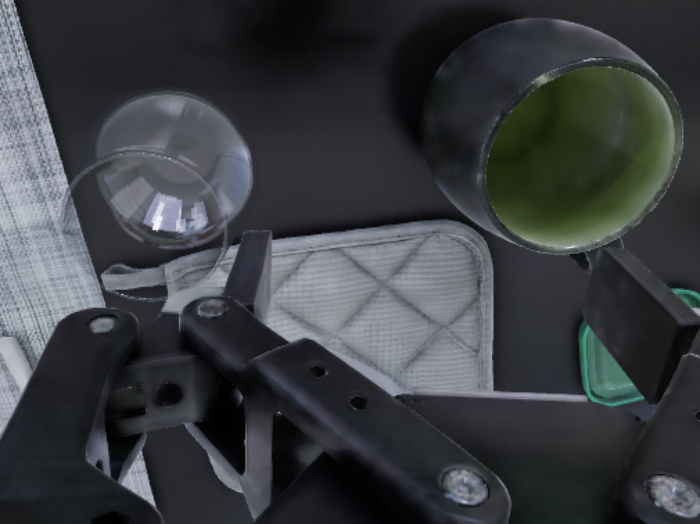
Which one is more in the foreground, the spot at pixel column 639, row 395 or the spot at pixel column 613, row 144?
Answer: spot at pixel column 613, row 144
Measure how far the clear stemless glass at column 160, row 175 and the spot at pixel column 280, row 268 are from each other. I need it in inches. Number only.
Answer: 3.6
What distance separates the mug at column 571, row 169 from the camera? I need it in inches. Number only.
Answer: 13.3
